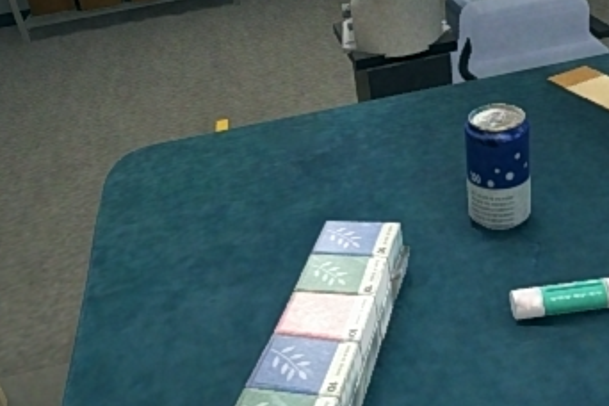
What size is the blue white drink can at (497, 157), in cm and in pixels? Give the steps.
Actual size ≈ 12.7 cm
Endpoints: (497, 103), (497, 229)
Size in pixels = 229 - 103 = 126 px
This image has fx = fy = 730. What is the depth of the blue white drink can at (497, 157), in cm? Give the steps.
Depth = focal length · actual size / size in pixels = 730 · 12.7 / 126 = 73.6 cm
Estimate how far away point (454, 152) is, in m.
0.908
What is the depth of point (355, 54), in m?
1.196
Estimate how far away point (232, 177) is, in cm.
92.7
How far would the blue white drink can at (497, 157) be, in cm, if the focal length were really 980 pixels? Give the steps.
Depth = focal length · actual size / size in pixels = 980 · 12.7 / 126 = 98.8 cm
